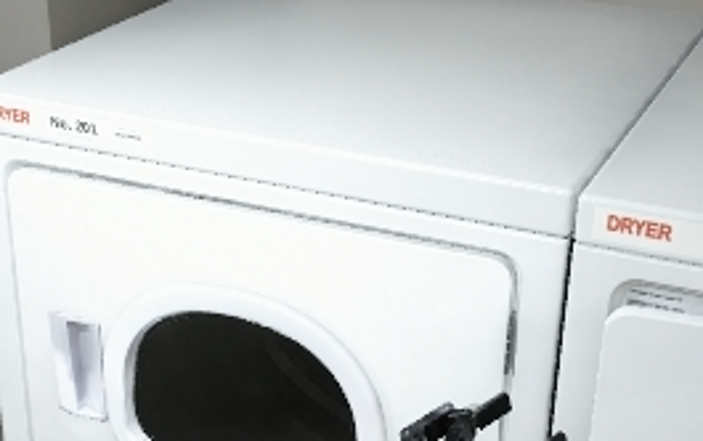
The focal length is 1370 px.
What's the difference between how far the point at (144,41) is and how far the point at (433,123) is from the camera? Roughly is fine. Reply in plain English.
Looks like 0.3 m.
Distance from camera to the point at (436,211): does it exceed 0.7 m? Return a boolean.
True
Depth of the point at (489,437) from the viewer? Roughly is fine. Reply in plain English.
Close to 1.4 m.
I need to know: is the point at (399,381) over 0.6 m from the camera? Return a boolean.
True
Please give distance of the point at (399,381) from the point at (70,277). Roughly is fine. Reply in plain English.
I'd say 0.4 m.
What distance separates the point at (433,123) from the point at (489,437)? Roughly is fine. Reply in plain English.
It comes to 0.3 m.
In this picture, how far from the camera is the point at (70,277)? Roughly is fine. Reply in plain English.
Somewhere near 1.5 m.
